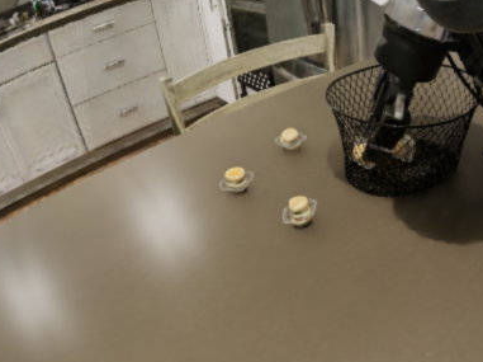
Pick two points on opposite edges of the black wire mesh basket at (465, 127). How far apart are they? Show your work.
Physical size ≈ 15.6 cm
Edge pixels: (336, 121), (461, 149)
Apparent size = √((461 - 336)² + (149 - 121)²) = 128 px
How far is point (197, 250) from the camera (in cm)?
47.7
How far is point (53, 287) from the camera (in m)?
0.446
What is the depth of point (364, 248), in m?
0.456
